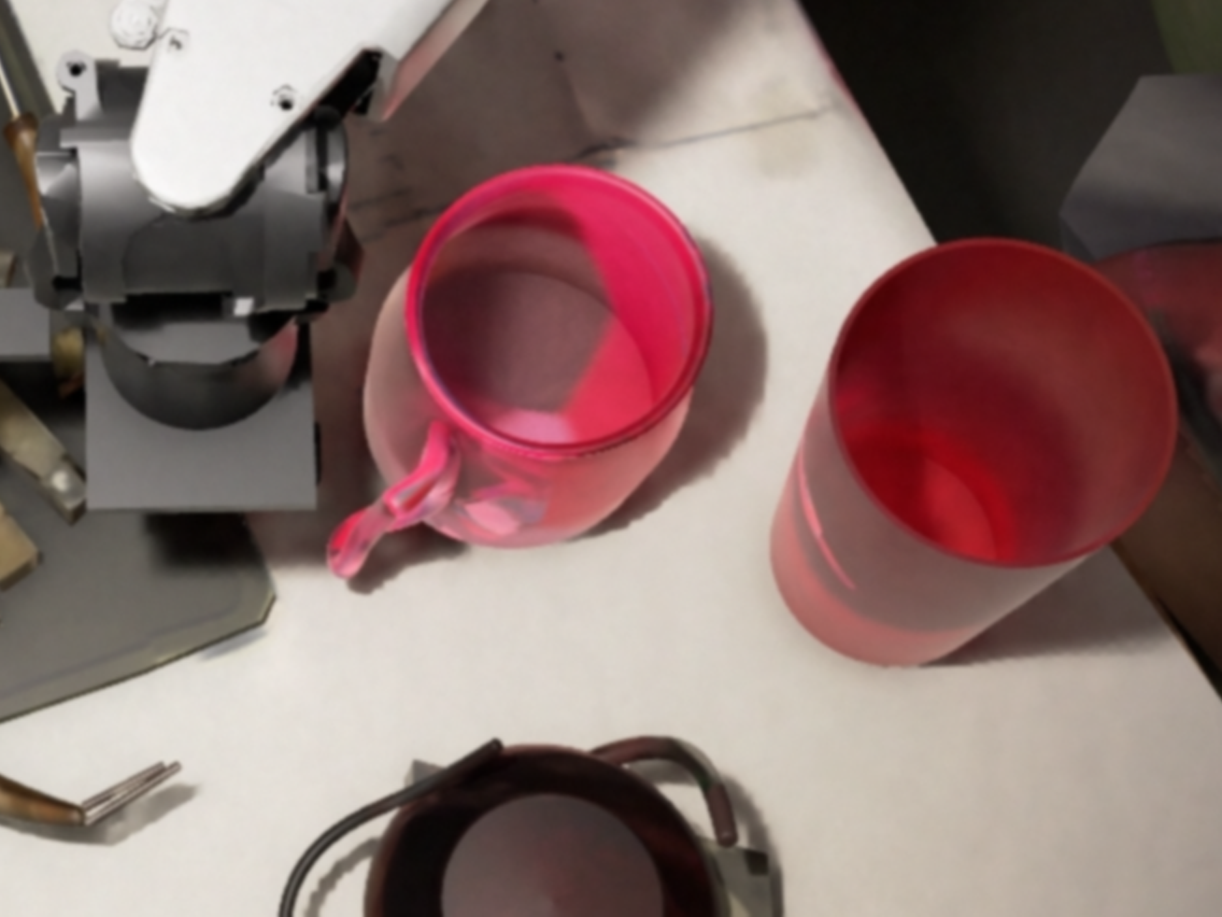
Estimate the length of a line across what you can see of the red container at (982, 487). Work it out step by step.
Physical span ≈ 9.4 cm
Opposite edges: (854, 304), (1051, 583)
Span in the image = √((1051 − 854)² + (583 − 304)²) = 342 px
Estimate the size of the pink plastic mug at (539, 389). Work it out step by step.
Physical span ≈ 10.0 cm
Opposite edges: (370, 352), (683, 421)
Span in the image = √((683 − 370)² + (421 − 352)²) = 321 px
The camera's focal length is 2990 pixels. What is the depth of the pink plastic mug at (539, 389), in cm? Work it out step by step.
Distance = focal length × physical span ÷ span in the image = 2990 × 10.0 ÷ 321 = 93.1 cm
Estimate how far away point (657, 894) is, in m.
0.87
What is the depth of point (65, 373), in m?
0.99
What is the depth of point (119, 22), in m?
0.72
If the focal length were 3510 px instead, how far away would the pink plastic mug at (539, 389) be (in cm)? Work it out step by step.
Distance = focal length × physical span ÷ span in the image = 3510 × 10.0 ÷ 321 = 109.3 cm
